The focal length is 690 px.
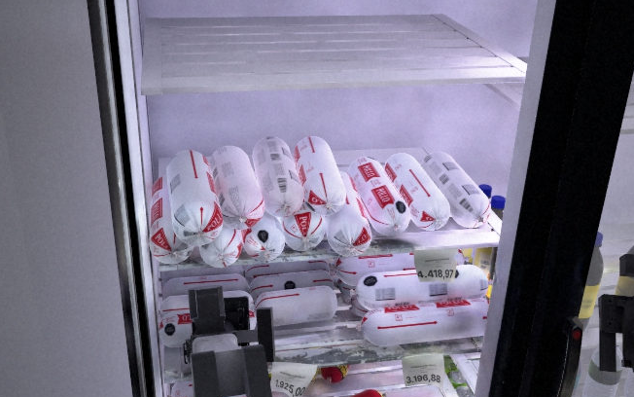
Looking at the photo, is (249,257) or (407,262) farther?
(407,262)

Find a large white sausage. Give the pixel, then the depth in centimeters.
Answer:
(271, 169), 120.2 centimeters

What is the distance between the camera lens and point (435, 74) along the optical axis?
1.108 metres

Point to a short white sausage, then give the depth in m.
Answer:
[324,305], 1.402 m

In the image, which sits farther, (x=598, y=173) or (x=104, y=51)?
(x=598, y=173)

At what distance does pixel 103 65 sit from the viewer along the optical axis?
85.2cm

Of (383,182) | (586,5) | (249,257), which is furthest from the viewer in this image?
(383,182)

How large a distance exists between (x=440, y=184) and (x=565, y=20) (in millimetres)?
424

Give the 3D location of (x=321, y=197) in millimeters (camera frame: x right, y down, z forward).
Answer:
(7, -2, 1169)

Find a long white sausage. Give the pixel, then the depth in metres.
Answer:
[403, 324], 1.329 metres

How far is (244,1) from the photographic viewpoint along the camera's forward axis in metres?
1.467

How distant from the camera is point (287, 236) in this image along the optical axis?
1185 mm

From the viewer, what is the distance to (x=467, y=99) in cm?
167.6

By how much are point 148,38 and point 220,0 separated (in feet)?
0.860

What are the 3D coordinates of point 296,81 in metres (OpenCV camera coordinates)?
(-0.032, -0.178, 1.052)

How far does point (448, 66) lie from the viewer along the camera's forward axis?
1151 mm

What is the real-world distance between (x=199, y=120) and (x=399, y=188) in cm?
50.1

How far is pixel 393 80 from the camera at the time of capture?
1.073m

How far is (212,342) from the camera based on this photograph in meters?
0.955

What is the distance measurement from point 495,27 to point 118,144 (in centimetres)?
102.1
